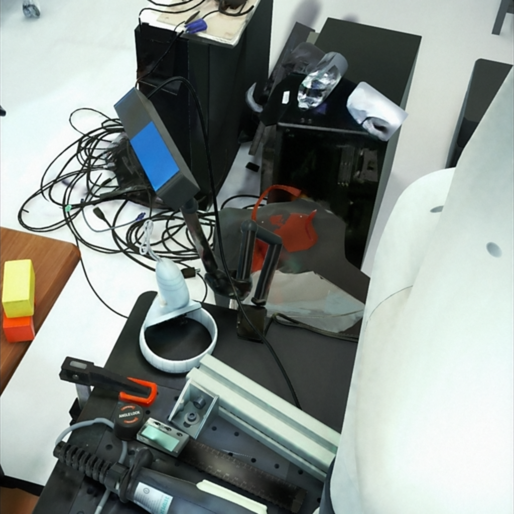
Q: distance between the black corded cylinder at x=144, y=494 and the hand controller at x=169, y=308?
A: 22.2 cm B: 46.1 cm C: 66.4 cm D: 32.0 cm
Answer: A
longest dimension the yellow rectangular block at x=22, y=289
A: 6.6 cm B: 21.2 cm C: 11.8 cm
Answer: A
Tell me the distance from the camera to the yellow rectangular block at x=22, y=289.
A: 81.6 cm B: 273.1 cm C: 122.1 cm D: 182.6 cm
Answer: A
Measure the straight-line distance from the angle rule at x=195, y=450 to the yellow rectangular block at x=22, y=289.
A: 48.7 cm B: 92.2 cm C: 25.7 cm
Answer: C
